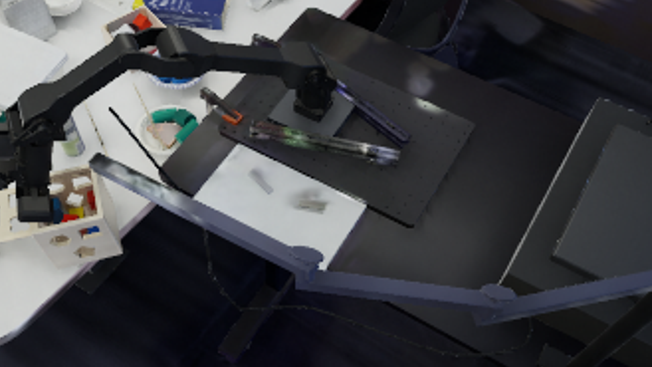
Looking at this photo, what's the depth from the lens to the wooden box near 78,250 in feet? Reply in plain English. Looking through the camera, the wooden box near 78,250 is about 4.3 feet away.
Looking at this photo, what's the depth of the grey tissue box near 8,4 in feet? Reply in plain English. Looking through the camera, the grey tissue box near 8,4 is about 5.1 feet away.
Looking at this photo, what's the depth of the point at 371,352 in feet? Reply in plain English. Looking through the camera, the point at 371,352 is about 6.6 feet away.
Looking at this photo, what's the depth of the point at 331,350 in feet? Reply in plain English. Looking through the camera, the point at 331,350 is about 6.6 feet away.
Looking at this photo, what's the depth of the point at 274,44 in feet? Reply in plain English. Looking through the camera, the point at 274,44 is about 4.7 feet away.
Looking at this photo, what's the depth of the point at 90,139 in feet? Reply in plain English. Looking through the camera, the point at 90,139 is about 4.9 feet away.
